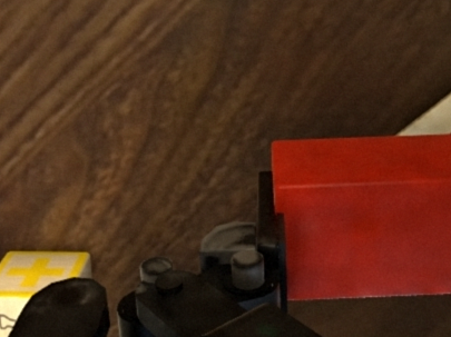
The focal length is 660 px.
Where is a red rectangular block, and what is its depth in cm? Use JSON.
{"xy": [422, 228], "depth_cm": 14.7}
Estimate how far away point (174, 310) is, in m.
0.110
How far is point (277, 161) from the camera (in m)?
0.156
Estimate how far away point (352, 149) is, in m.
0.162
